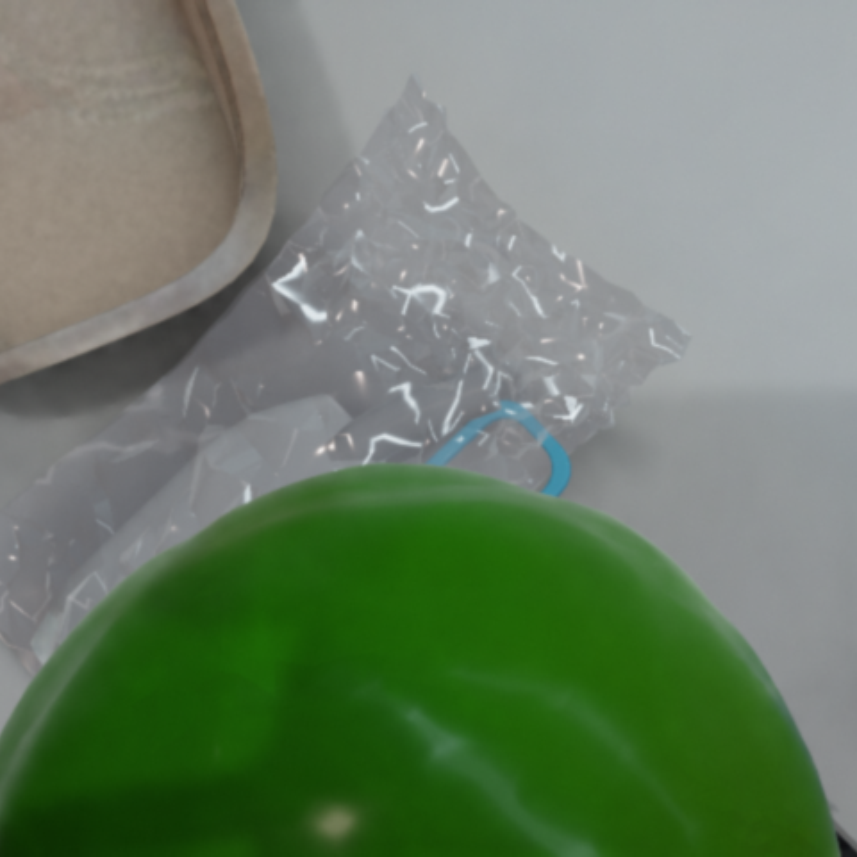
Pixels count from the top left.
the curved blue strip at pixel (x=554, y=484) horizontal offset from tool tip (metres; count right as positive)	+0.019
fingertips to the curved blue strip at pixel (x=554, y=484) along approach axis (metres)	0.101
